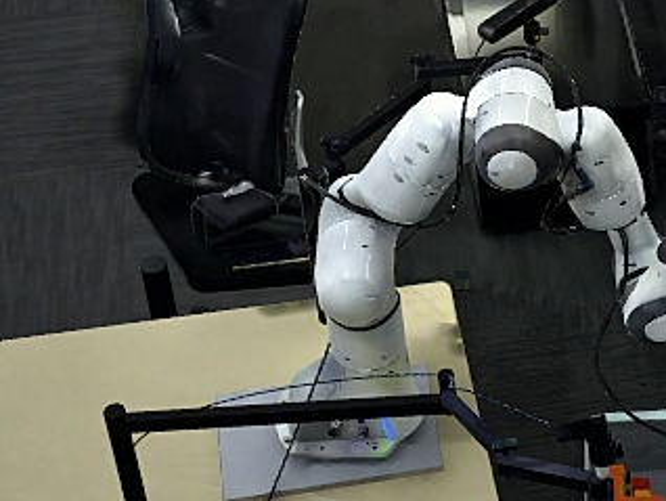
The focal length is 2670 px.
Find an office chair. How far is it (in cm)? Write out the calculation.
Position in the image: (200, 126)
Opposite edges: (138, 117), (288, 115)
Span in pixels = sqrt((288 - 138)^2 + (117 - 115)^2) = 150 px
Physical span ≈ 26.5 cm
Distance = focal length * physical span / span in pixels = 2670 * 26.5 / 150 = 471.7 cm
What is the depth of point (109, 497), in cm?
394.8
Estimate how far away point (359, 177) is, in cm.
376.5
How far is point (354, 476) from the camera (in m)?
3.946
